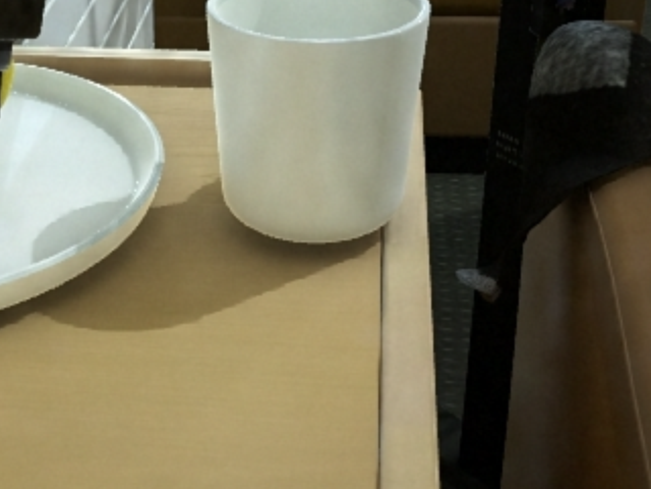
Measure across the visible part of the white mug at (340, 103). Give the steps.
Physical span ~ 8.3 cm
Edges: (215, 114), (416, 97)
Span in the image = sqrt((416 - 215)**2 + (114 - 97)**2) = 202 px
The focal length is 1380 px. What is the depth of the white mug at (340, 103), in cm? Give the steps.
Depth = focal length * physical span / span in the image = 1380 * 8.3 / 202 = 56.7 cm
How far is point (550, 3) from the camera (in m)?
1.06
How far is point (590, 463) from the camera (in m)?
0.61
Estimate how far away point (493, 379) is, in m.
1.41
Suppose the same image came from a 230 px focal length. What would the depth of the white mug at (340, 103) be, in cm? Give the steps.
Depth = focal length * physical span / span in the image = 230 * 8.3 / 202 = 9.5 cm
